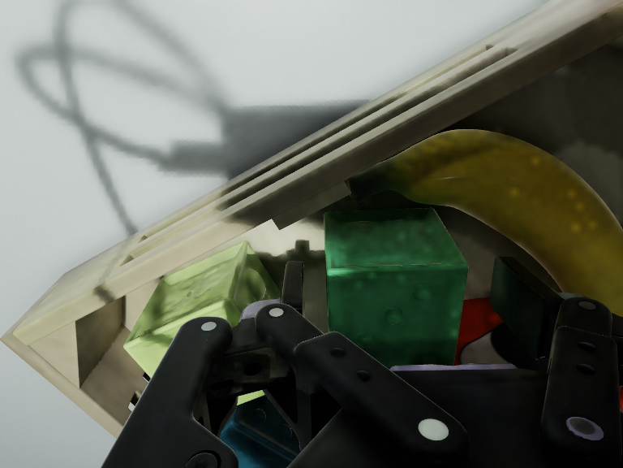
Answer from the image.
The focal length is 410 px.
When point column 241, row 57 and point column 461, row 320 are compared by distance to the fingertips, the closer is point column 461, row 320.
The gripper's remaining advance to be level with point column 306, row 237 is 41 mm.
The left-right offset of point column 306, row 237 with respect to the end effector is 37 mm left.
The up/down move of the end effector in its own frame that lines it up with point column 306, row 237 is 1 mm up.
